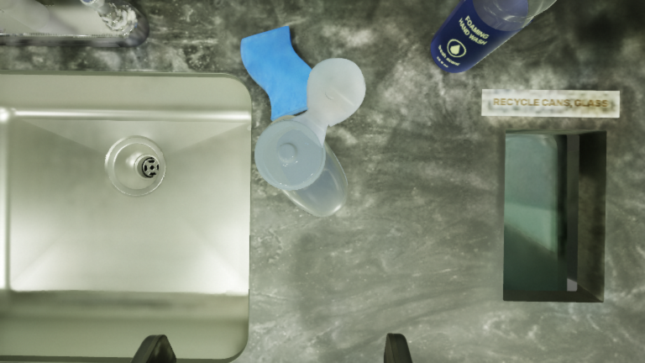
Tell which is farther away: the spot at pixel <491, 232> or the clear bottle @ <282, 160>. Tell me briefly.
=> the spot at pixel <491, 232>
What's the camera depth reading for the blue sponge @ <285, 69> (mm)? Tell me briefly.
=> Close to 329 mm.
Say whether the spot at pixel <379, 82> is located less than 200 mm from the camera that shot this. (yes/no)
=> No.
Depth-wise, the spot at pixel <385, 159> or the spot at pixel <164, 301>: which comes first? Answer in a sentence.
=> The nearer one is the spot at pixel <385, 159>.
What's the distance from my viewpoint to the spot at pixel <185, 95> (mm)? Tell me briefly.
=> Roughly 440 mm.
